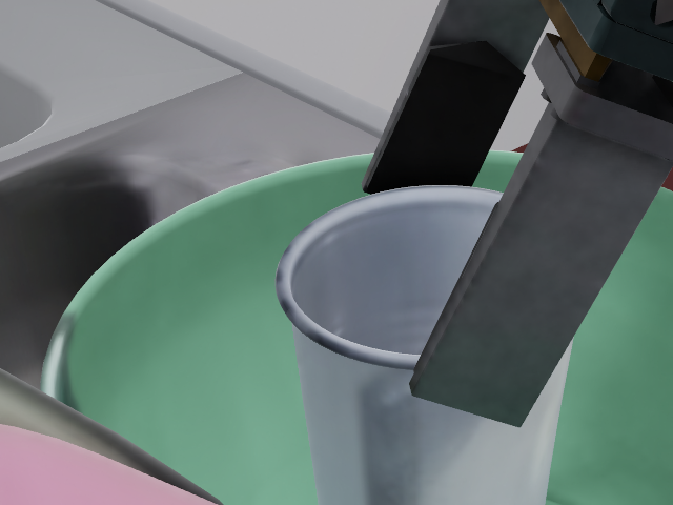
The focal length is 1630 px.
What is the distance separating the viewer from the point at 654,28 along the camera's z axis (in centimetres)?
25.6

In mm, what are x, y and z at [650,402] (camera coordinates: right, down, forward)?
(85, 40, 440)

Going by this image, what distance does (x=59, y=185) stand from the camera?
0.703m

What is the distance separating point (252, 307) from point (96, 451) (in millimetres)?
321

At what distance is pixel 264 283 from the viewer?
0.450 m

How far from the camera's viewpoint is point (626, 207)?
0.299 m

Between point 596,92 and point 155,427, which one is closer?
point 596,92

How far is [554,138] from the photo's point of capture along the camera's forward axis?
290 millimetres

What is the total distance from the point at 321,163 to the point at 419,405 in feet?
0.420

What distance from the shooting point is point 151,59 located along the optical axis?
31.40 inches

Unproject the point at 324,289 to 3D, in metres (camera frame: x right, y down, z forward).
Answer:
(-0.003, 0.009, 0.379)

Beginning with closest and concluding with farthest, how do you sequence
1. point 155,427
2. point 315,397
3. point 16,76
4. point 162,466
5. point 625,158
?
1. point 162,466
2. point 625,158
3. point 315,397
4. point 155,427
5. point 16,76

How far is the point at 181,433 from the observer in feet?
1.387

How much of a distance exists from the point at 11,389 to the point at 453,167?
0.273 m

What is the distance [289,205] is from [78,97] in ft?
1.119

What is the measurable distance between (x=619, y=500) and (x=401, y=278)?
9.0cm

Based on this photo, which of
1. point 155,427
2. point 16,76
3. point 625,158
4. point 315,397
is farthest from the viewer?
point 16,76

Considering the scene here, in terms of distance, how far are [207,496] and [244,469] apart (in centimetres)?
30.7

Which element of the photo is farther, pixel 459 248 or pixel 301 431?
pixel 301 431

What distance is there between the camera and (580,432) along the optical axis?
0.446 metres

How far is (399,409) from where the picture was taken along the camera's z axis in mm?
337

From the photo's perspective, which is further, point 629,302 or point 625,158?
point 629,302

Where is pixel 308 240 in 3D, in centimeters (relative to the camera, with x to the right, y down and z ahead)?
(-0.6, -0.3, 36.9)
